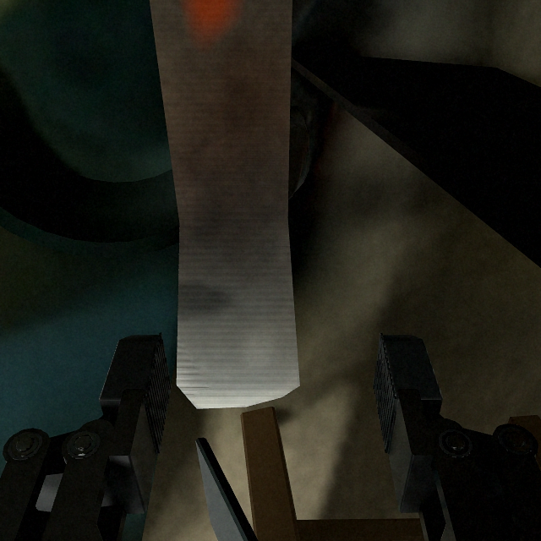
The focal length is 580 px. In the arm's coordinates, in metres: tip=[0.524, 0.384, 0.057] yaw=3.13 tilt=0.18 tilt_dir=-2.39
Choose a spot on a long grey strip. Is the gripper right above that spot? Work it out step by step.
Long grey strip: pixel (226, 510)
Going straight down, the gripper lands at: (260, 301)
Offset right in the picture ≈ -0.012 m
Offset up in the picture ≈ -0.080 m
Picture right, in the arm's axes = (cos(yaw), sin(yaw)) = (cos(3.13), sin(3.13)) = (-1.000, 0.012)
Picture up, in the arm's axes = (-sin(yaw), cos(yaw)) = (-0.012, -1.000)
Move = offset right * picture right + offset up * picture up = -0.012 * (-1.000, 0.012) + (-0.080) * (-0.012, -1.000) = (0.013, 0.080) m
New position = tip + move = (0.524, 0.384) + (0.013, 0.080) = (0.537, 0.464) m
Length of the move = sqrt(0.013^2 + 0.080^2) = 0.081 m
Lined up (within 0.02 m)? 0.081 >= 0.02, so no
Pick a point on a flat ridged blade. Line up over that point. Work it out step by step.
Flat ridged blade: pixel (209, 87)
Going straight down, the gripper lands at: (260, 301)
Offset right in the picture ≈ -0.011 m
Offset up in the picture ≈ 0.053 m
Picture right, in the arm's axes = (cos(yaw), sin(yaw)) = (cos(3.13), sin(3.13)) = (-1.000, 0.012)
Picture up, in the arm's axes = (-sin(yaw), cos(yaw)) = (-0.012, -1.000)
Move = offset right * picture right + offset up * picture up = -0.011 * (-1.000, 0.012) + 0.053 * (-0.012, -1.000) = (0.010, -0.053) m
New position = tip + move = (0.524, 0.384) + (0.010, -0.053) = (0.534, 0.331) m
Length of the move = sqrt(0.010^2 + (-0.053)^2) = 0.054 m
Lined up before moving (within 0.02 m)? 0.054 >= 0.02, so no
